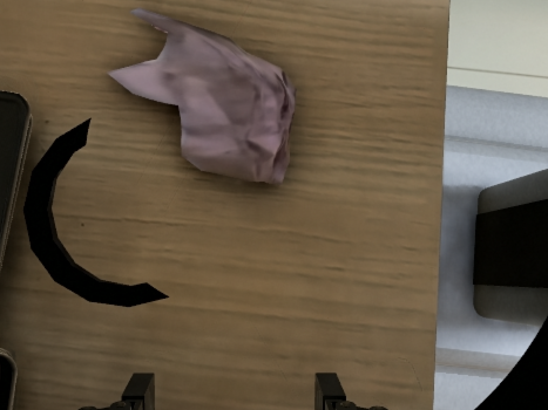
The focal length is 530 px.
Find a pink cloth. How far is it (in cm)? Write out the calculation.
Location: (218, 93)
Opposite edges: (120, 69), (290, 132)
Span in pixels = sqrt((290 - 120)**2 + (132 - 69)**2) = 181 px
True span ~ 9.0 cm
Depth = focal length * true span / span in pixels = 530 * 9.0 / 181 = 26.4 cm
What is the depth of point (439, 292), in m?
0.67
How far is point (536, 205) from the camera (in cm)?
55.5
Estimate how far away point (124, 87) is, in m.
0.27
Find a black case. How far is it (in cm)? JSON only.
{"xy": [5, 385], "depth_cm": 20.4}
